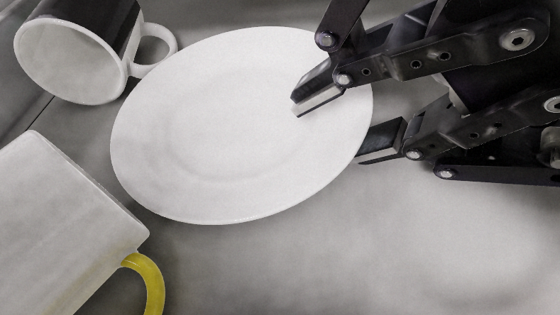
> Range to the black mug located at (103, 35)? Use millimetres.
219
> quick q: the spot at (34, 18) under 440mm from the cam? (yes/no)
Yes
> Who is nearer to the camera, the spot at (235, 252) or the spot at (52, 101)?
spot at (235, 252)
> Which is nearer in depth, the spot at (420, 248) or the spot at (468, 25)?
spot at (468, 25)
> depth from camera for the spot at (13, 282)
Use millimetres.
103
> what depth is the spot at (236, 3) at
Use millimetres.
338
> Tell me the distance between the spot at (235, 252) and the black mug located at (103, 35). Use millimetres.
194
